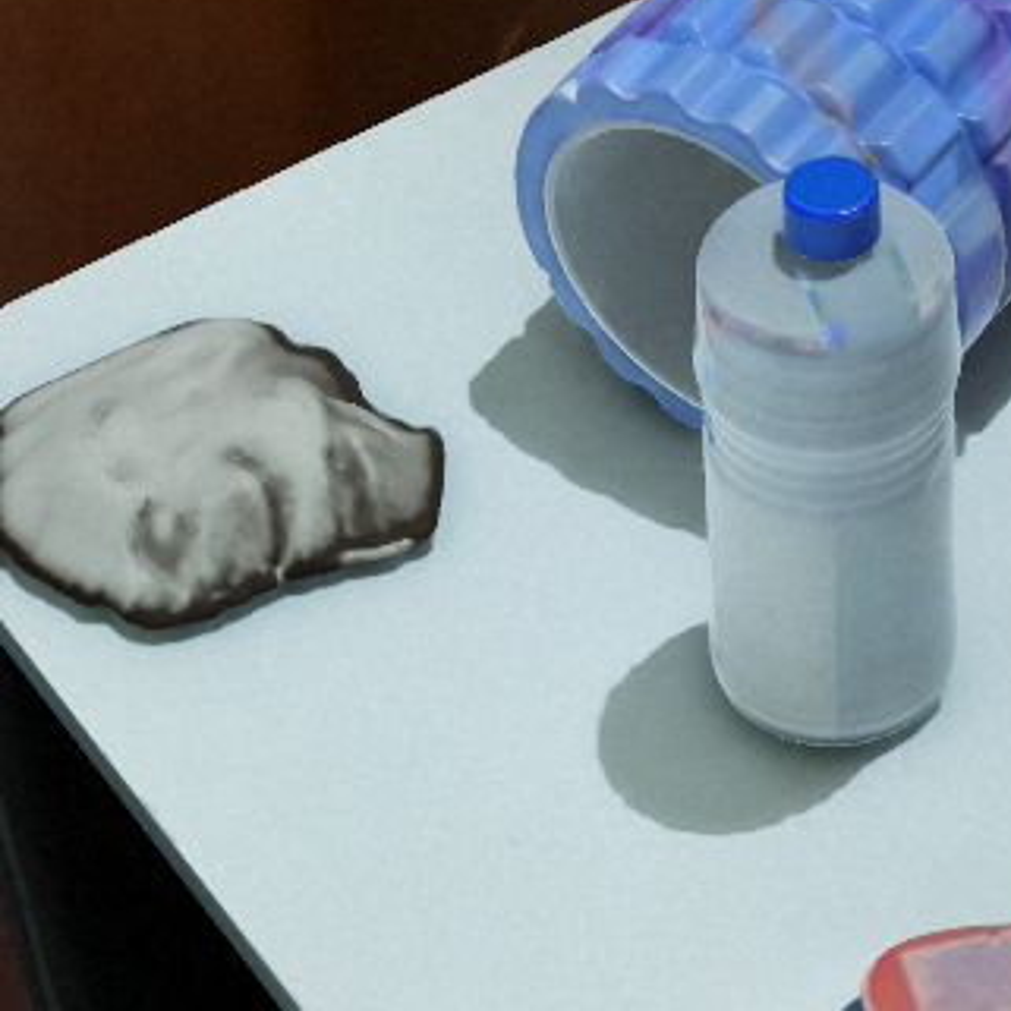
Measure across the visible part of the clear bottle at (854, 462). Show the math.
Physical size ≈ 6.4 cm
Endpoints: (705, 462), (954, 462)
Size in pixels = 954 − 705 = 249 px
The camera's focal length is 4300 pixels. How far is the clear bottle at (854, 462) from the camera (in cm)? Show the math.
Distance from the camera = focal length × physical size / size in pixels = 4300 × 6.4 / 249 = 110.5 cm
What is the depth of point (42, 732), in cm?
128.6
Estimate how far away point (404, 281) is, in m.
1.292
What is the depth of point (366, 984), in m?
1.117
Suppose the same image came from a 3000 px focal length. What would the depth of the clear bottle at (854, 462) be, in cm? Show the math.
Distance from the camera = focal length × physical size / size in pixels = 3000 × 6.4 / 249 = 77.1 cm
